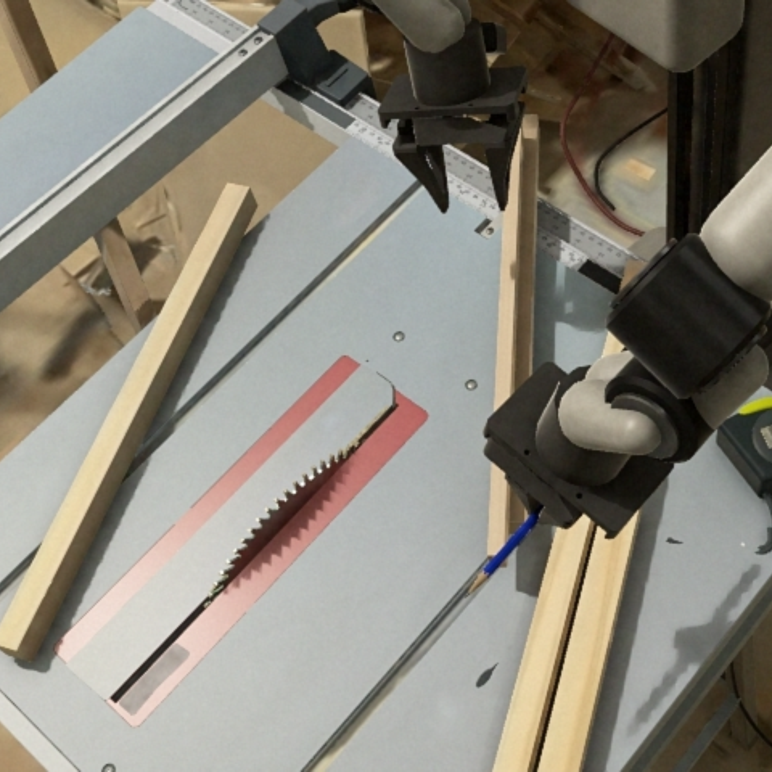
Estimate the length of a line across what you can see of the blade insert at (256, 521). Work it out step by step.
Physical span: about 33.4 cm
Edges: (93, 689), (392, 384)
Apparent span = sqrt((392 - 93)^2 + (689 - 384)^2) = 427 px
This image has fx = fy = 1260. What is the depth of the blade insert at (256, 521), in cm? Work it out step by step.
Distance = focal length * physical span / apparent span = 1260 * 33.4 / 427 = 98.6 cm
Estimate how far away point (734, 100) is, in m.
1.314
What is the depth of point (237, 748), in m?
0.919
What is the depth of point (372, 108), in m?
1.244
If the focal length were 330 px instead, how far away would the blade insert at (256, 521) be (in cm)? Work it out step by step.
Distance = focal length * physical span / apparent span = 330 * 33.4 / 427 = 25.8 cm
